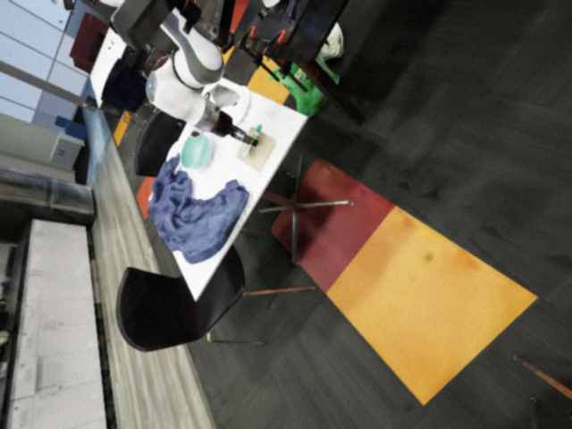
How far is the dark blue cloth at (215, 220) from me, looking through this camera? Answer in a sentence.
Relative to the camera, the dark blue cloth at (215, 220) sits at a depth of 834 mm.
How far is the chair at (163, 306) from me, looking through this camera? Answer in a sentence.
Relative to the camera, the chair at (163, 306) sits at a depth of 1285 mm.
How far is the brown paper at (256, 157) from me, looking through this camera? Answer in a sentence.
Relative to the camera, the brown paper at (256, 157) sits at a depth of 879 mm.
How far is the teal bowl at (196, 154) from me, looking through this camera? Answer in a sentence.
Relative to the camera, the teal bowl at (196, 154) sits at a depth of 1147 mm.
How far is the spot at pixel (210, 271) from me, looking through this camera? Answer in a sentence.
Relative to the camera, the spot at pixel (210, 271) sits at a depth of 915 mm.
